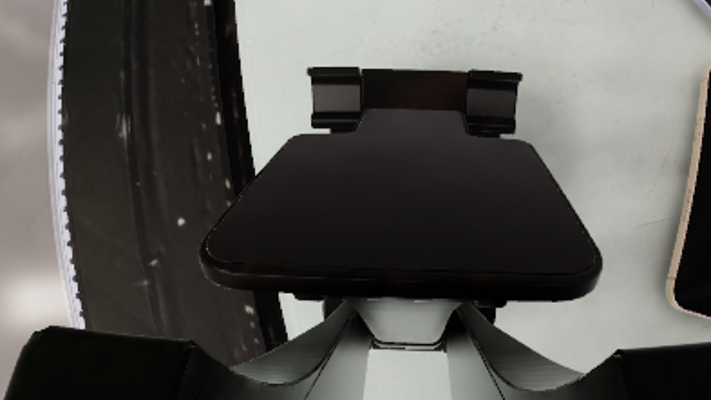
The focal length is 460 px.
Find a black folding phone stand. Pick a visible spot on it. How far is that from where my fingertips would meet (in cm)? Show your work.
Where the fingertips would meet: pixel (406, 284), depth ≈ 14.1 cm
Black folding phone stand: pixel (440, 236), depth ≈ 6.9 cm
Forward = object depth - fingertip depth = 6.9 - 14.1 = -7.2 cm
Right of the fingertips ≈ 0.6 cm
Down from the fingertips ≈ -1.3 cm
Total distance = sqrt(forward^2 + right^2 + down^2) = sqrt((-7.2)^2 + 0.6^2 + (-1.3)^2) = 7.3 cm
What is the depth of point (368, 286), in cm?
6.1
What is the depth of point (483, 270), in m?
0.06
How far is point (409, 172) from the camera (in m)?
0.09
